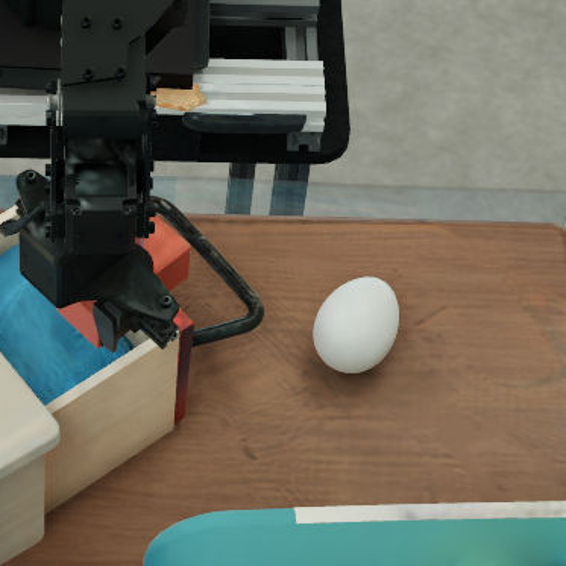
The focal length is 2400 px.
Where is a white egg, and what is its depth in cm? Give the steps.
Position in the image: (343, 319)
Edge pixels: (323, 360), (392, 290)
Size in pixels = sqrt((392 - 323)^2 + (360 - 290)^2) = 98 px
Real size: about 5.3 cm
Distance from the camera = focal length * real size / size in pixels = 2400 * 5.3 / 98 = 129.8 cm
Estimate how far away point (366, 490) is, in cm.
122.1
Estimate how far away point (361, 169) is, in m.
2.213
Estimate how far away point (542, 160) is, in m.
2.230
